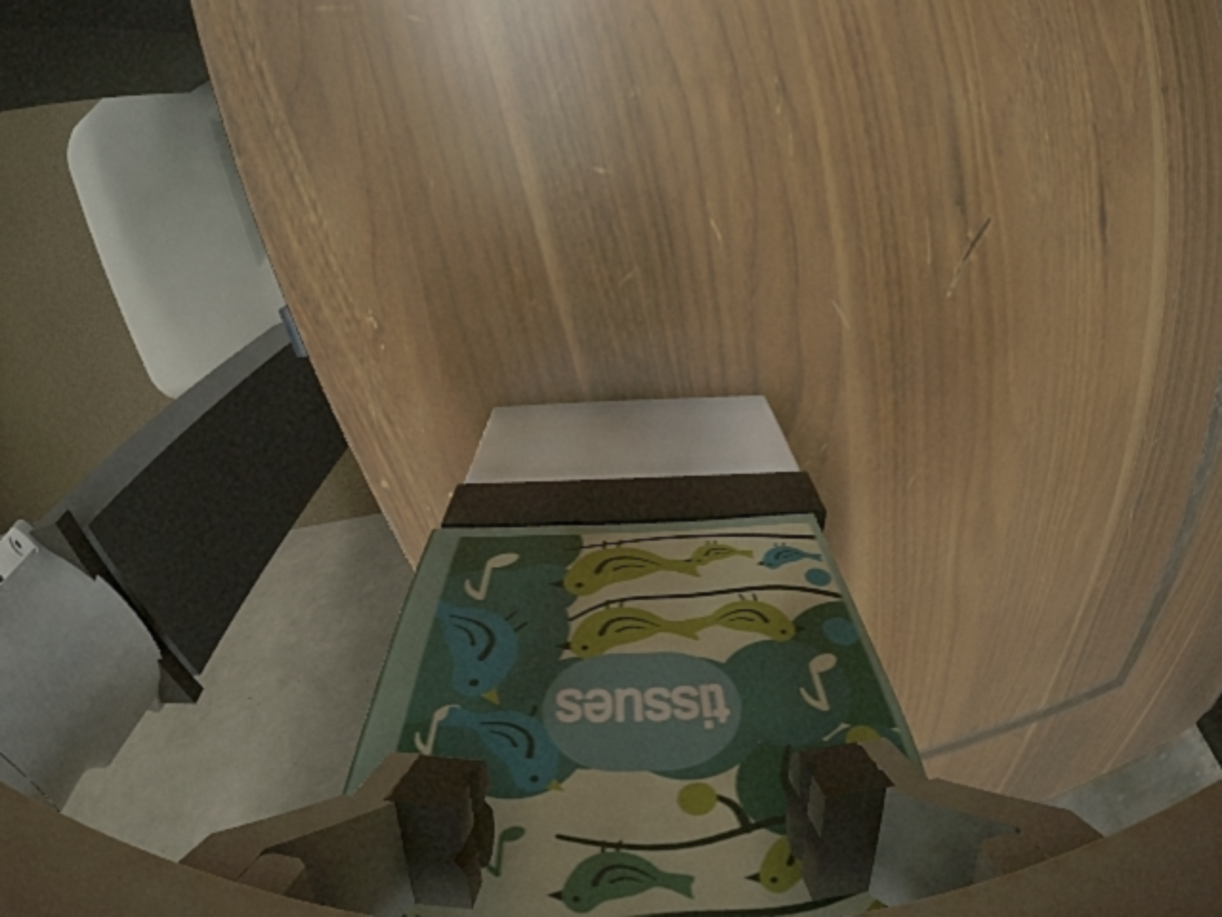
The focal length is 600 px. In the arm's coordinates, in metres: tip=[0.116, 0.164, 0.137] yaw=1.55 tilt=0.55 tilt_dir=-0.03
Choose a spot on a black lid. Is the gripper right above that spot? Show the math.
Black lid: pixel (590, 507)
Spot straight below the gripper: (626, 362)
Error right in the image ≈ -0.012 m
Error up in the image ≈ -0.015 m
Image right, in the arm's axes = (cos(yaw), sin(yaw)) = (cos(1.55), sin(1.55)) = (0.021, 1.000)
Image up, in the arm's axes = (-sin(yaw), cos(yaw)) = (-1.000, 0.021)
Move = error right × image right + error up × image up = -0.012 × (0.021, 1.000) + (-0.015) × (-1.000, 0.021) = (0.015, -0.012) m
Goal = tip + move = (0.116, 0.164) + (0.015, -0.012) = (0.131, 0.152) m
Distance to move = √(0.015² + (-0.012)²) = 0.019 m
Lined up (within 0.02 m)? 0.019 < 0.02, so yes
